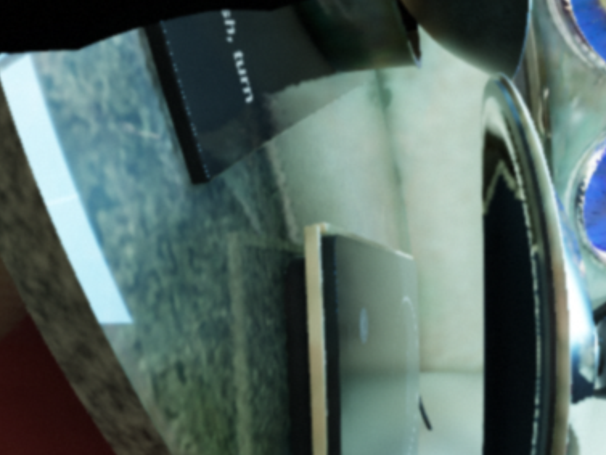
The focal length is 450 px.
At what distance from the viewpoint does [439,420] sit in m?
0.694

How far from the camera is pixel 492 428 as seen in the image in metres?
0.373

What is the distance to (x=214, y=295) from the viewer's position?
0.636ft

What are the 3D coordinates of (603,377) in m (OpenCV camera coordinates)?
(0.200, 0.089, 0.239)

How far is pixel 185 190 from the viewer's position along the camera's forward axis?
0.182m

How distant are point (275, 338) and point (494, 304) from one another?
0.265 metres

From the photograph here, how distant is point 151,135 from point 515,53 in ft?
0.812

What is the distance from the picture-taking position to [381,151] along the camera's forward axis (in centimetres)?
60.3

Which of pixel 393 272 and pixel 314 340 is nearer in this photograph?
pixel 314 340

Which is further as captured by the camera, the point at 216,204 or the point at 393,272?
the point at 393,272

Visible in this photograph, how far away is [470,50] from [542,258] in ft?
0.791

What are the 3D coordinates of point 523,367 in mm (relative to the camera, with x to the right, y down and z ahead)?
(201, 120, 360)

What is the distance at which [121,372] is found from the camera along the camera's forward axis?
13.7cm

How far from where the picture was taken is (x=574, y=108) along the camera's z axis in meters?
0.584

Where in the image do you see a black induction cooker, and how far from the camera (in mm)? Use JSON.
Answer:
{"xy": [346, 430], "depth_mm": 239}

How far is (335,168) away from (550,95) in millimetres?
426

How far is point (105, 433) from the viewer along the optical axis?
161 mm

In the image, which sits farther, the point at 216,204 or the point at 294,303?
the point at 294,303
